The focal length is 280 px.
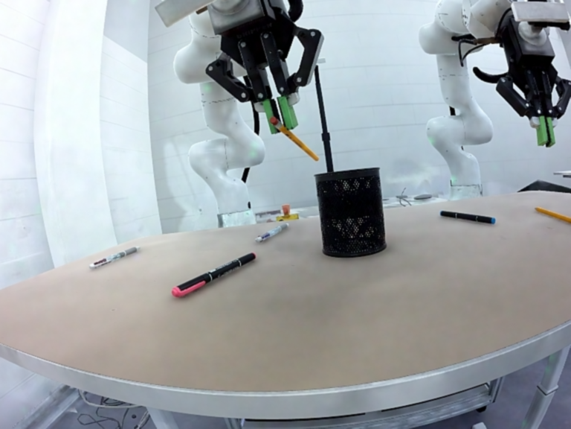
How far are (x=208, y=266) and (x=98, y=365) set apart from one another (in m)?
0.225

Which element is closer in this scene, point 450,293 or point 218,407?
point 218,407

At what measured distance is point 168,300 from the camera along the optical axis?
0.243 meters

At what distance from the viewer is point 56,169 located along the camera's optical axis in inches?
48.00

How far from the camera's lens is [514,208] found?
428mm

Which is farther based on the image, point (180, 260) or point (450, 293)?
point (180, 260)

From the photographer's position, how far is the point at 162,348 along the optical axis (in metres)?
0.157

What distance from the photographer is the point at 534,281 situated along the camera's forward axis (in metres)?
0.155

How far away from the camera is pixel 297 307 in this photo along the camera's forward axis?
0.673ft

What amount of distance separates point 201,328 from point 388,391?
0.132m

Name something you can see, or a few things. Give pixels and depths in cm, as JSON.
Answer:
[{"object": "black mesh pen holder", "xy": [358, 198], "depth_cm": 30.3}, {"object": "dark pen", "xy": [481, 220], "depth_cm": 36.2}, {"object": "yellow pencil", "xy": [275, 121], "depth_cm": 26.6}]

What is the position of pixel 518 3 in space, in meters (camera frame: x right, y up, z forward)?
(0.265, 0.240, 0.177)

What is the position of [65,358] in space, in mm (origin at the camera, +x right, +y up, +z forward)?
(-150, -98, 134)

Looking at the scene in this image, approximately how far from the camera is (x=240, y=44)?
250mm

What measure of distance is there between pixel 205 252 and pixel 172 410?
33.6 centimetres

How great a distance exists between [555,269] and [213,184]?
0.861m

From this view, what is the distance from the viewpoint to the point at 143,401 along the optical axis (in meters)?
0.120

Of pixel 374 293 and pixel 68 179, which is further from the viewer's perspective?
pixel 68 179
